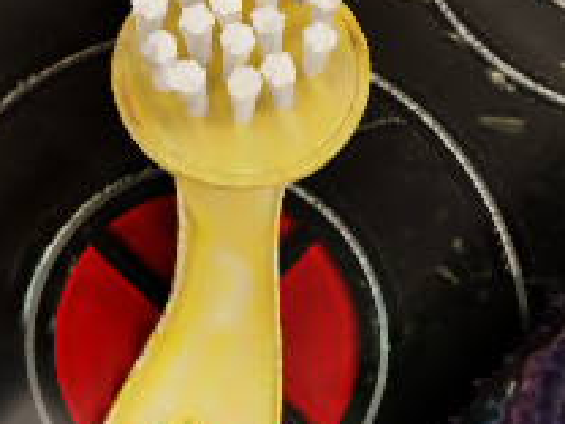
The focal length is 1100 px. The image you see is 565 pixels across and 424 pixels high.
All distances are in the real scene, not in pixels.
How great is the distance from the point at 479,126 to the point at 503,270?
0.025m

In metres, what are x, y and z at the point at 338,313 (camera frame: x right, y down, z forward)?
(0.009, 0.017, 0.187)

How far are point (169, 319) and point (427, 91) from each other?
0.191 feet

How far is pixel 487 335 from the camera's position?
188mm

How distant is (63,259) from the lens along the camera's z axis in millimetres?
186

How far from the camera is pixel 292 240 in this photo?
187 mm

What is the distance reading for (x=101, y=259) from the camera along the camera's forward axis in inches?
7.33

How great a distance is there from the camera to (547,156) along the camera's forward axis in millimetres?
189

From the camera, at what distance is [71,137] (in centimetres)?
18.6

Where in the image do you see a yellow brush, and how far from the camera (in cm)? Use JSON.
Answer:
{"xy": [234, 53], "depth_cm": 15.9}

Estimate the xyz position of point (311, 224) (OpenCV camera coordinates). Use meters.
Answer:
(0.005, 0.002, 0.187)

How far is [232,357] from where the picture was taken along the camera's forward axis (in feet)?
0.593

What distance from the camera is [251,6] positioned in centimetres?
17.7
